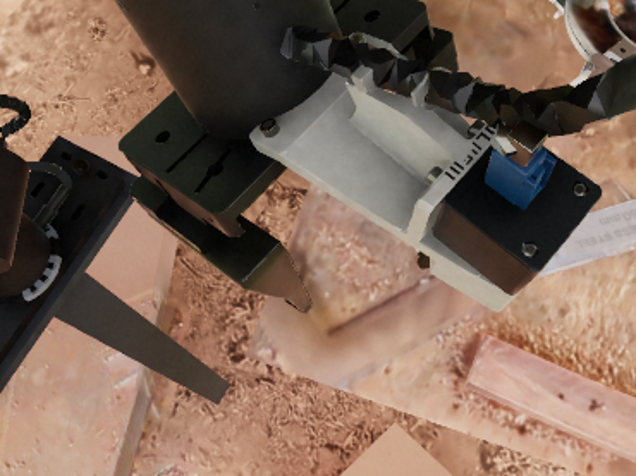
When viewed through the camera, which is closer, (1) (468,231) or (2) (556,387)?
(1) (468,231)

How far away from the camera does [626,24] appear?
0.543 m

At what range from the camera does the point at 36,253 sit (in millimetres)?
478

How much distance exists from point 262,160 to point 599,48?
0.412 meters

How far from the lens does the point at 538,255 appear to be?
0.159m

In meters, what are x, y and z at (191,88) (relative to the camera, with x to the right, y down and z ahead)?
(-0.037, -0.044, 0.198)

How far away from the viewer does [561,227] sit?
0.162m

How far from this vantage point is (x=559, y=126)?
0.141m

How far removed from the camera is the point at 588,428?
45.1 centimetres

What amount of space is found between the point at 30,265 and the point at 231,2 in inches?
14.20

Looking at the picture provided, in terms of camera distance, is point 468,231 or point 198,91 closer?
point 468,231

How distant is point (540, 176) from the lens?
0.153m

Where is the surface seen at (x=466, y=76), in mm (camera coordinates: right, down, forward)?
(36, -39, 161)

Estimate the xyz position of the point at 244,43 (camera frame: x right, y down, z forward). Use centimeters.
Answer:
(-2.0, -5.3, 18.2)

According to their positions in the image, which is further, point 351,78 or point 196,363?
point 196,363

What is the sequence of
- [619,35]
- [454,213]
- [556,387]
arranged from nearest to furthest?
[454,213] < [556,387] < [619,35]

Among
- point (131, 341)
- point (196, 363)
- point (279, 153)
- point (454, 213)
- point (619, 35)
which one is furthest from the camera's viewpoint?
point (196, 363)

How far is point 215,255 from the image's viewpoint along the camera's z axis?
224 mm

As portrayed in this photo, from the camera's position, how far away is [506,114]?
0.486 feet

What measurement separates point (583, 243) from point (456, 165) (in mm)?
377

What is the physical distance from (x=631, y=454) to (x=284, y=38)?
39.5 cm

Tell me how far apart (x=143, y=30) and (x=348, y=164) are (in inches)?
2.68
